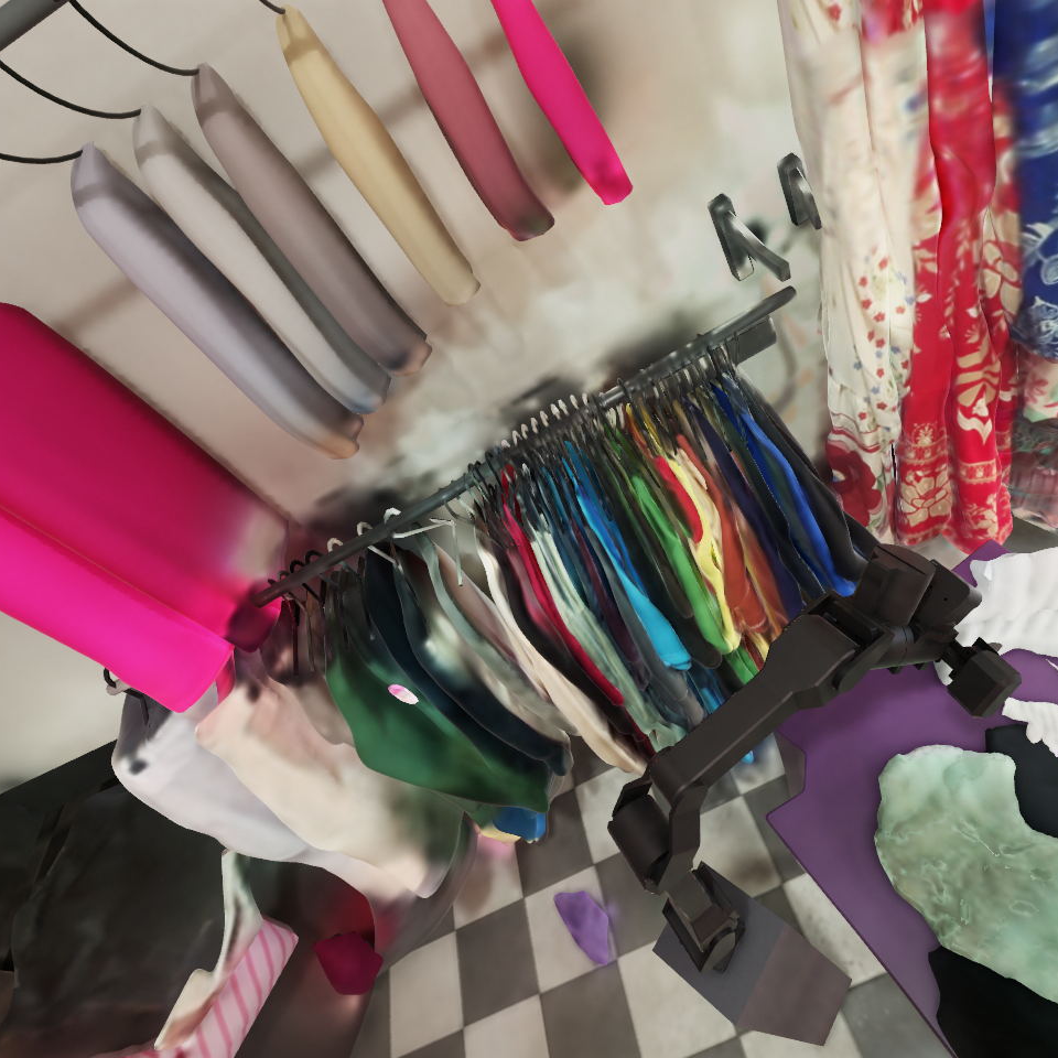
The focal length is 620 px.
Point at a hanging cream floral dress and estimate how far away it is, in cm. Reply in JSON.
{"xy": [838, 164], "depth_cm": 75.4}
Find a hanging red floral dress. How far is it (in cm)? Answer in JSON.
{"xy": [931, 229], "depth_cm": 77.2}
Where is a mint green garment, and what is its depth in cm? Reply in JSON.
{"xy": [1044, 914], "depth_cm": 71.4}
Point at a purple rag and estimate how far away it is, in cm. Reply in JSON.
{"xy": [595, 925], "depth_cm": 158.9}
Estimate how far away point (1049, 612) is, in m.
0.90
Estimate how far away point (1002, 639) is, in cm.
90.6
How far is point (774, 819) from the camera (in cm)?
92.5
